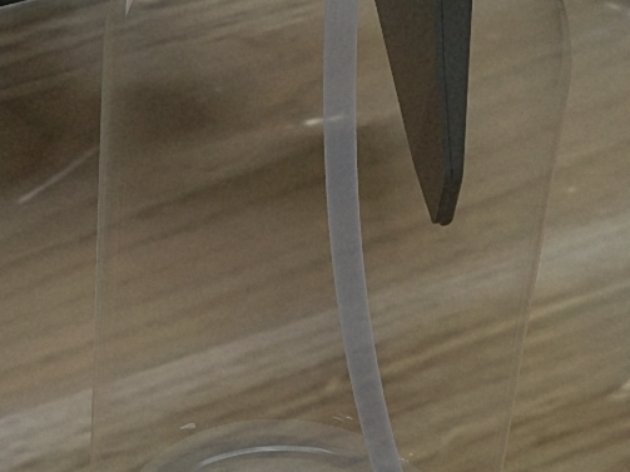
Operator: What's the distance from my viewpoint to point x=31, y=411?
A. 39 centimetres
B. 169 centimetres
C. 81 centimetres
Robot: A. 39 centimetres
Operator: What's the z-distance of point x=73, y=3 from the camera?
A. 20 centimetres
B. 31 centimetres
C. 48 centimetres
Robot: C. 48 centimetres
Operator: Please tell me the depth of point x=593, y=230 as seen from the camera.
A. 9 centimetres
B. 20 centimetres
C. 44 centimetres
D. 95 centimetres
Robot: C. 44 centimetres
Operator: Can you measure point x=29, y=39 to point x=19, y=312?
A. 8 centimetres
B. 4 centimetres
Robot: A. 8 centimetres
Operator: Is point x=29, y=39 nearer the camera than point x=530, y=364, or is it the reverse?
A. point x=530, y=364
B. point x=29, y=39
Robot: A. point x=530, y=364
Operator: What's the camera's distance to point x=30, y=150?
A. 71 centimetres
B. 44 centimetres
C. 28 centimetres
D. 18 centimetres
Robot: B. 44 centimetres
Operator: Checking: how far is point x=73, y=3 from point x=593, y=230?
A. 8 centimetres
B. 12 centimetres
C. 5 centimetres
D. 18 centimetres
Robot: B. 12 centimetres
